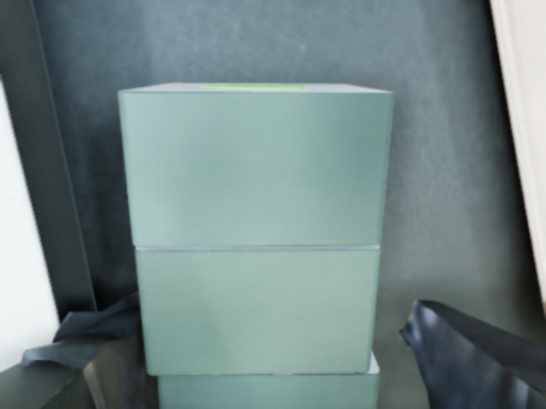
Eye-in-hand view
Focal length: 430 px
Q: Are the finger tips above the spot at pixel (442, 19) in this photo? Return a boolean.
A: False.
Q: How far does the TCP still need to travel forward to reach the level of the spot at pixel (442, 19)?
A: The spot at pixel (442, 19): 0.8in.
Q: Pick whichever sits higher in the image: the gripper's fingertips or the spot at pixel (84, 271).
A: The spot at pixel (84, 271) is higher in the image.
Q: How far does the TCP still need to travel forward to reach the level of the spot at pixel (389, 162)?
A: The spot at pixel (389, 162): 0.8in.
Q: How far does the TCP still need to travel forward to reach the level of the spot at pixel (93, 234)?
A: The spot at pixel (93, 234): 0.7in.
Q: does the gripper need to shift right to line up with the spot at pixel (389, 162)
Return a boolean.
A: True
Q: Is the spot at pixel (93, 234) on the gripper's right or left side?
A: I'd say left.
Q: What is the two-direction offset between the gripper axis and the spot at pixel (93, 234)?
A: Move the gripper 1.8in to the left and 0.5in up.
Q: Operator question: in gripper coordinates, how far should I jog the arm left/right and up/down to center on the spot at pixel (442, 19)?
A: The alignment correction needed for the spot at pixel (442, 19) in the gripper's frame is 1.3in to the right and 2.3in up.
